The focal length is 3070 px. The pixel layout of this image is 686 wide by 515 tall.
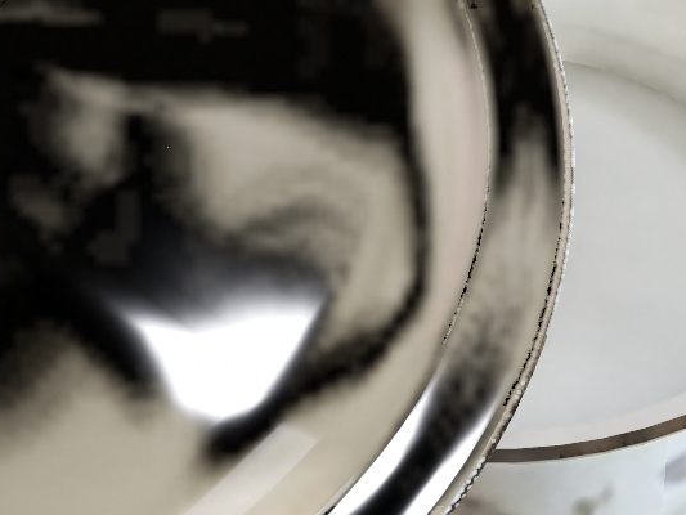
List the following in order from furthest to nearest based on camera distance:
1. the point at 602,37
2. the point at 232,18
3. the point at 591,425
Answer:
the point at 602,37 > the point at 591,425 > the point at 232,18

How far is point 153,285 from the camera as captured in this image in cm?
39.5

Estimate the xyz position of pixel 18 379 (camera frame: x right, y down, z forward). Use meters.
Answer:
(-0.041, 0.015, 0.386)

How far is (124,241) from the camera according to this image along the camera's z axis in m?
0.398

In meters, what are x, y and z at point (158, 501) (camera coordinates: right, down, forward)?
(-0.023, 0.030, 0.382)

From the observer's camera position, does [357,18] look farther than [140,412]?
Yes

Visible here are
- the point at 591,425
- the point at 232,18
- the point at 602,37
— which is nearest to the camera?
the point at 232,18

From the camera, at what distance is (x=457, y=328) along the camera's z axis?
0.408m

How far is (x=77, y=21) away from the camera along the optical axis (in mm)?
417

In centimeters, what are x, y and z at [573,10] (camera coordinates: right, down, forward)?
(4.2, -4.5, 56.1)

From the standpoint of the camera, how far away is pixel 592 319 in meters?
0.523

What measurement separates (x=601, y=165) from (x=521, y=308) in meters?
0.139

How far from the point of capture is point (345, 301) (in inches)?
15.78

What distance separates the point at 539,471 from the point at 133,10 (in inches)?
3.91

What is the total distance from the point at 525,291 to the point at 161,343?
5.3 centimetres

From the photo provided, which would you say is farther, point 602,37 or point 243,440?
point 602,37

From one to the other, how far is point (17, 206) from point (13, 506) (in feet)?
0.138

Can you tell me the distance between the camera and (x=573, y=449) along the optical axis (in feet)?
1.493

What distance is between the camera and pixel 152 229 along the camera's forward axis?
1.312 ft

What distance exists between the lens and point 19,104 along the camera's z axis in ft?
1.335

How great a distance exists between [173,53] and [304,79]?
0.060ft

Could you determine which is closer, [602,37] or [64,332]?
[64,332]

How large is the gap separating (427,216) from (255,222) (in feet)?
0.081
